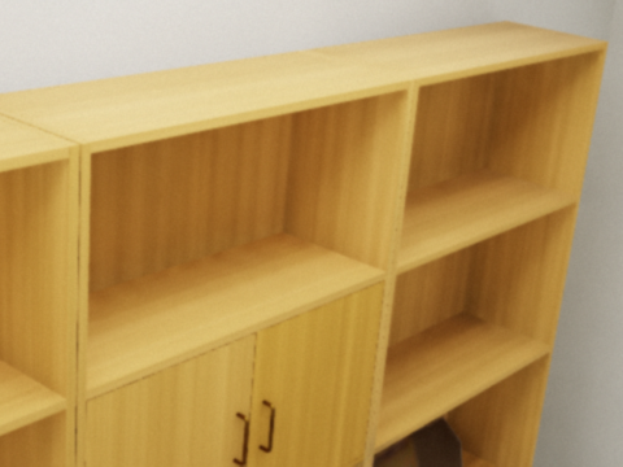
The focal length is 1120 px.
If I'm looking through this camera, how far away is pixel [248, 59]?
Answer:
about 2.3 m
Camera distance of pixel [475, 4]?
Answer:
about 2.9 m
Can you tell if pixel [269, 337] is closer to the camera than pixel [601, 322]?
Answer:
yes
